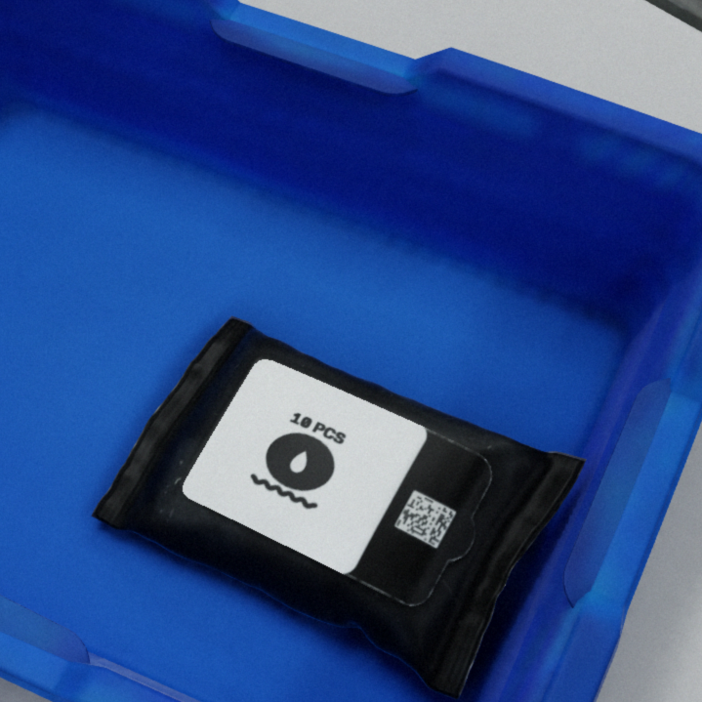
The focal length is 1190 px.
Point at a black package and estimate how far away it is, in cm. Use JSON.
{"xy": [354, 540], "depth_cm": 36.4}
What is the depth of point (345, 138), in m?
0.424
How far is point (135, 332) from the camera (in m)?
0.438
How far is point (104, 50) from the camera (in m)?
0.448
